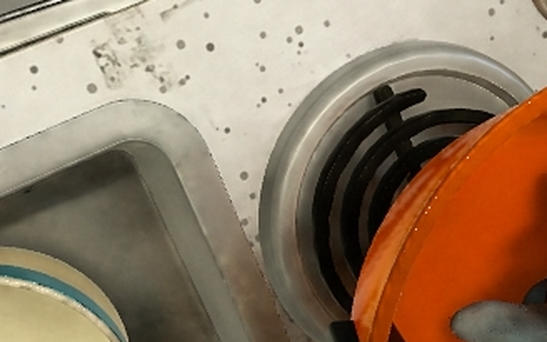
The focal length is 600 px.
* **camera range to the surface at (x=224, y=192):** 0.22 metres
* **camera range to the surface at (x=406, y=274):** 0.13 metres
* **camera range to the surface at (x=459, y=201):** 0.18 metres
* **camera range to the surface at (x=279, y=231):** 0.22 metres
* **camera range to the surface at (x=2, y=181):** 0.20 metres
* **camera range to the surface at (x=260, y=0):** 0.22 metres
